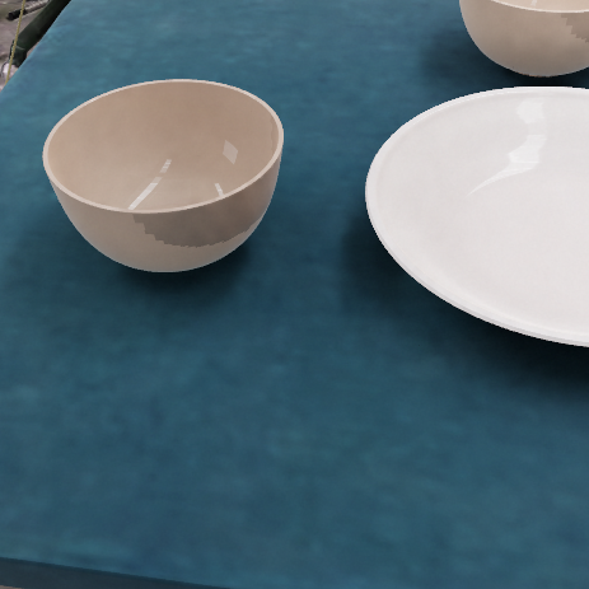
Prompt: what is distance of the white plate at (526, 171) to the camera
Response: Approx. 528 mm.

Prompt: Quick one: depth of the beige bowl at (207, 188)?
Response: Approx. 521 mm.

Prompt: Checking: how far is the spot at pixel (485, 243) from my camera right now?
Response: Approx. 484 mm.

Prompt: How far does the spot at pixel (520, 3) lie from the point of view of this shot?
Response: Approx. 654 mm.

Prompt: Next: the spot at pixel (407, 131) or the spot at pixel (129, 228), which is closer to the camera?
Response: The spot at pixel (129, 228).

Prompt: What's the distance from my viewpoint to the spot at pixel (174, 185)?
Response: Approx. 524 mm.

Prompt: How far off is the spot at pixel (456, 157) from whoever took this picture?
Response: Approx. 524 mm.

